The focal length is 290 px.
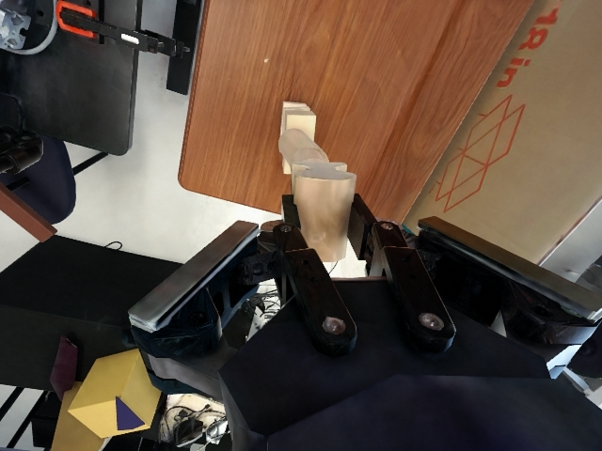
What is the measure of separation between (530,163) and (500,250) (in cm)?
30.7

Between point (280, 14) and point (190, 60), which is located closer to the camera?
point (280, 14)

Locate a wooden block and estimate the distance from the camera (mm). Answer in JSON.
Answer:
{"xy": [291, 118], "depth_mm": 287}

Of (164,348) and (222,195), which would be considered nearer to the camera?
(164,348)

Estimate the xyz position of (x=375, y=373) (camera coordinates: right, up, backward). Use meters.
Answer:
(0.018, -0.036, -0.071)

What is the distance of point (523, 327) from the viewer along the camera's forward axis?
90 millimetres

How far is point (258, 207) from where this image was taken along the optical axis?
0.428m

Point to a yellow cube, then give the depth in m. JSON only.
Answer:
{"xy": [121, 396], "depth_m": 0.877}

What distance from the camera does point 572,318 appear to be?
8.8 centimetres

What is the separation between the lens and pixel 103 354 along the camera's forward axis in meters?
1.028

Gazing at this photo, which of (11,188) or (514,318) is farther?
(11,188)

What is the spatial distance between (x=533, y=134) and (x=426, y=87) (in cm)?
12.8

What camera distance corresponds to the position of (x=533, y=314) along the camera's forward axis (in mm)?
88

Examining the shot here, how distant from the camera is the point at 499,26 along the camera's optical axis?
1.141ft

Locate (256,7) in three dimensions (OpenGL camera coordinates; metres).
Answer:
(-0.049, 0.234, -0.310)

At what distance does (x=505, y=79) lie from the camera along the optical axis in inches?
14.91

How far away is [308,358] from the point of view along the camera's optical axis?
73mm

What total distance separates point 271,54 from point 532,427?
0.374 metres

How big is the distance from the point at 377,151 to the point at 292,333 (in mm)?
366
